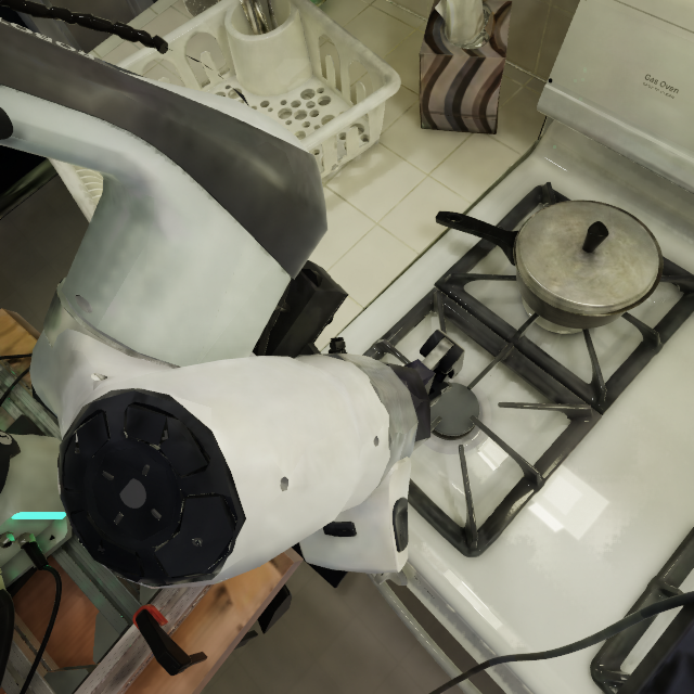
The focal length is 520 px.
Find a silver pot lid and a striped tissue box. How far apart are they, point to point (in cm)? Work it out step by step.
Silver pot lid: at (555, 257), depth: about 59.0 cm
Striped tissue box: at (455, 95), depth: about 73.0 cm
Offset across the image: about 26.5 cm
Depth offset = 73.0 - 59.0 = 14.0 cm
Straight-line distance = sqrt(offset across the image^2 + depth offset^2) = sqrt(26.5^2 + 14.0^2) = 30.0 cm
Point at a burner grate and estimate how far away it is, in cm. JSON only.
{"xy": [670, 324], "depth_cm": 64.1}
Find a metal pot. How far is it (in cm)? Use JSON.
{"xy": [566, 318], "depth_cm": 60.6}
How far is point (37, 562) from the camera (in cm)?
59.5
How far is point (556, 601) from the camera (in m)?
0.544
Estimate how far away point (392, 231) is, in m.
0.742
